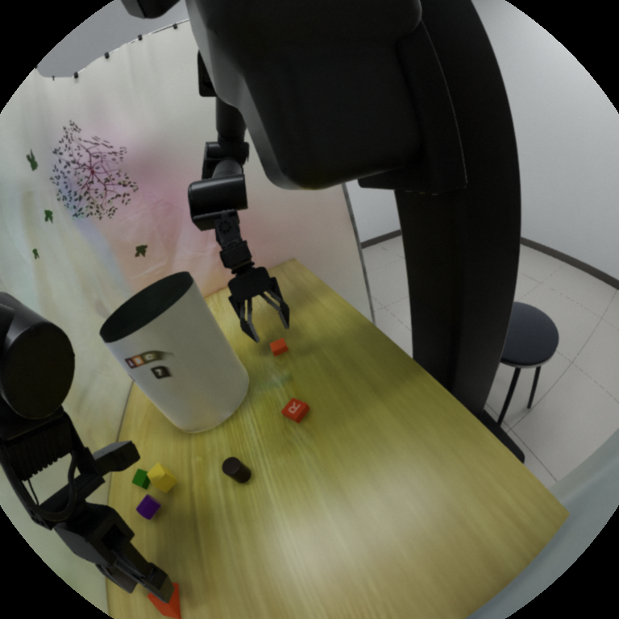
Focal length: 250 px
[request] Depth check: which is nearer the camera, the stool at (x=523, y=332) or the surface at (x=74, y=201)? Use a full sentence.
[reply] Of the surface at (x=74, y=201) and the stool at (x=523, y=332), the one nearer the lens is the surface at (x=74, y=201).
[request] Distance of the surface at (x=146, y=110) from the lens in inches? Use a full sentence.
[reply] Looking through the camera, the surface at (x=146, y=110) is about 21.1 inches away.
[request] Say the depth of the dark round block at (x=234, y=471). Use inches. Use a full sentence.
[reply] The range from the camera to the dark round block at (x=234, y=471) is 10.3 inches.
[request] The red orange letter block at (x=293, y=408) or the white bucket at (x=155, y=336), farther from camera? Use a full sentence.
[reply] Ranking the red orange letter block at (x=293, y=408) and the white bucket at (x=155, y=336) by depth, the farther comes out as the red orange letter block.
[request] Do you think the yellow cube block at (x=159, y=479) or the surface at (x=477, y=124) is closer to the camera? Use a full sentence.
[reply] Between the surface at (x=477, y=124) and the yellow cube block at (x=159, y=479), the nearer to the camera turns out to be the surface at (x=477, y=124).
